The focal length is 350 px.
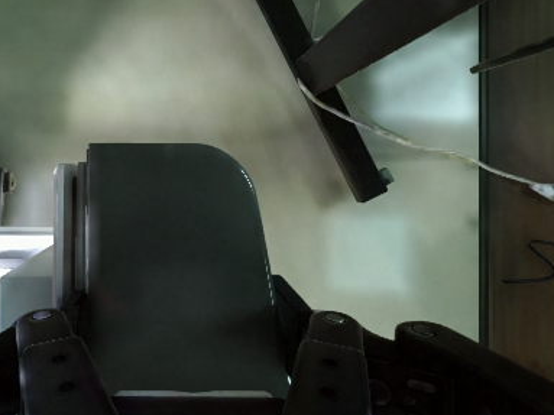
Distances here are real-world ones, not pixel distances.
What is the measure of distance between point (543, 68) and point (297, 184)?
2.169ft

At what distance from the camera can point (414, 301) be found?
1005 mm

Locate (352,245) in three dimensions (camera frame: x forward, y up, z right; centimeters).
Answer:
(94.5, -7.7, 14.9)

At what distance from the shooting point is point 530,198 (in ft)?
3.493

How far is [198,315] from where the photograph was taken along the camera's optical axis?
111 mm

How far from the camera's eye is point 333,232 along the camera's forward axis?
3.044ft

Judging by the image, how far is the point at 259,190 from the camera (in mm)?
863

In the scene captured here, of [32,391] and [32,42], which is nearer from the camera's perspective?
[32,391]

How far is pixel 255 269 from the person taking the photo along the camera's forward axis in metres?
0.115

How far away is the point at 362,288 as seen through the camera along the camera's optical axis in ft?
3.161

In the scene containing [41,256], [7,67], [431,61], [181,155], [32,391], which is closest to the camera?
[32,391]

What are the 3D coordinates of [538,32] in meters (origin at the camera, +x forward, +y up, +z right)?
(1.030, 0.443, 0.595)

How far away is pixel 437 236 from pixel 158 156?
3.225 feet

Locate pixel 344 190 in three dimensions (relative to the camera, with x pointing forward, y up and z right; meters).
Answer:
(0.926, 0.053, 0.136)

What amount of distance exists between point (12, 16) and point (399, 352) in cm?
96.6

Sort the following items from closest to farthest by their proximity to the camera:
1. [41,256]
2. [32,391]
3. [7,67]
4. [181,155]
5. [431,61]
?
[32,391], [181,155], [41,256], [7,67], [431,61]

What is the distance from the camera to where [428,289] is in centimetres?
101.3

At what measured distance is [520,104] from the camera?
103.4 cm

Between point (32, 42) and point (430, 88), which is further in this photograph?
point (430, 88)

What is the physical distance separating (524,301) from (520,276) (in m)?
0.059

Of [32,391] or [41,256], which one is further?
[41,256]

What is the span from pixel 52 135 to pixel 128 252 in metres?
0.785

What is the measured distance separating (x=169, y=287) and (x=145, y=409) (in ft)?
0.160
